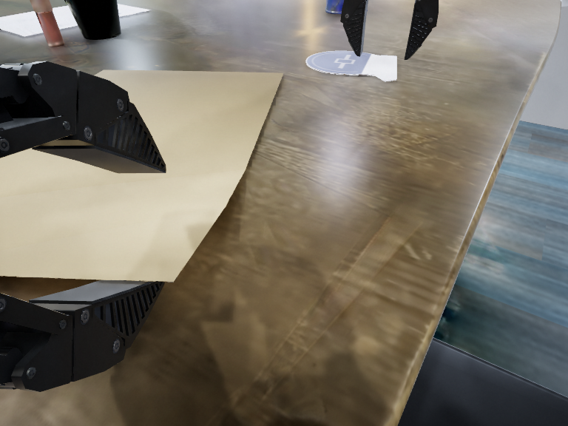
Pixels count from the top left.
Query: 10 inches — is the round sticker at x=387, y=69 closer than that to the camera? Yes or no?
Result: No
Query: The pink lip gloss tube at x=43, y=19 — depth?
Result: 23.1 inches
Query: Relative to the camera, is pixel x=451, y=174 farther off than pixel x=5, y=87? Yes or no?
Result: Yes
